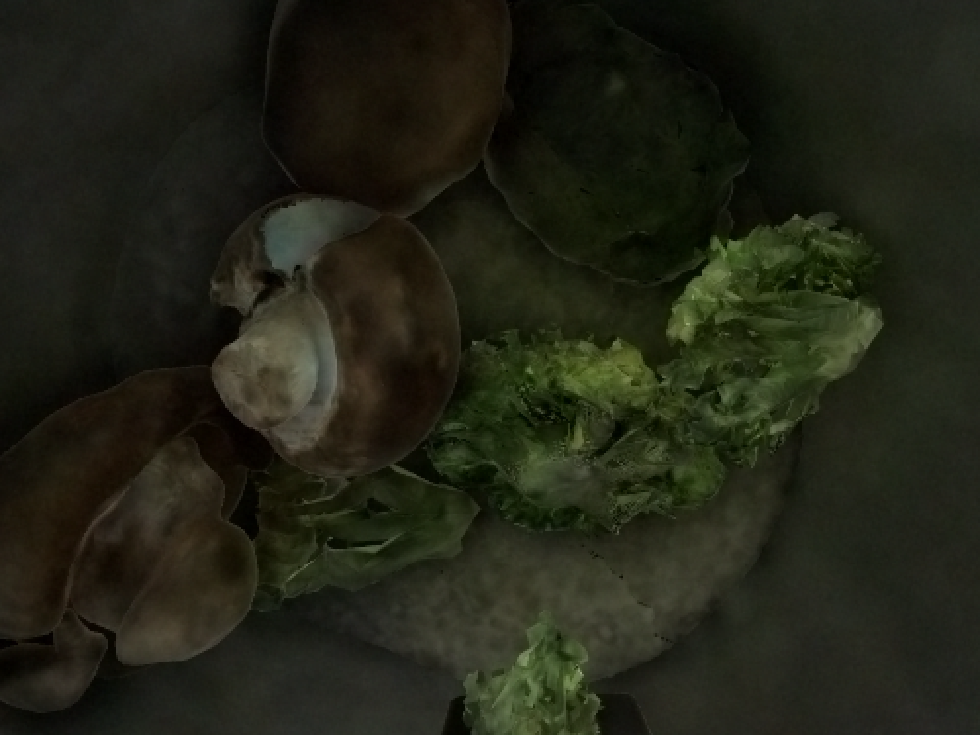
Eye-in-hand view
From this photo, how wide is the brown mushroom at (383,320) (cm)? About 4cm.
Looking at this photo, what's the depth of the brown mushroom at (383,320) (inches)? About 4in.
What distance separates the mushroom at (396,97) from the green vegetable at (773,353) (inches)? About 3in.
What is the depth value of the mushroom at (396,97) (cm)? About 12cm.
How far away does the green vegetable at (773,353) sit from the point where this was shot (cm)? About 13cm.
